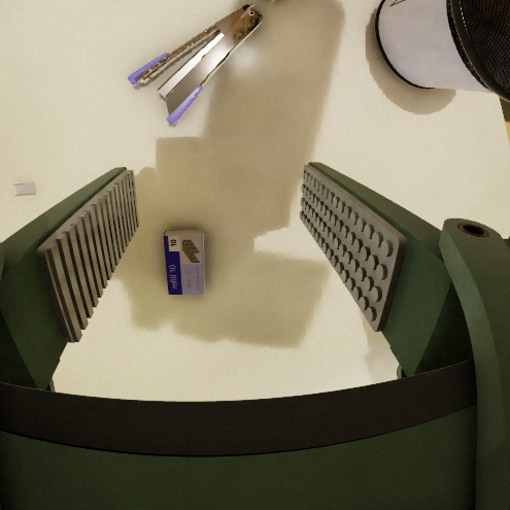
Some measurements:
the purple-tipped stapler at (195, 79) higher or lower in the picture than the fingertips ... higher
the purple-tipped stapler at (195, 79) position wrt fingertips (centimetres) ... left 1.3; up 4.8; forward 8.8
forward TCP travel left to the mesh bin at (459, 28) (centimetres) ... 1.0
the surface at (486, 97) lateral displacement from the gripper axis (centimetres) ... right 23.6
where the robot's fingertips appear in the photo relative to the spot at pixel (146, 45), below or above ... below
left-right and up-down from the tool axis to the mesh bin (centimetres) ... right 11.2; up 8.1
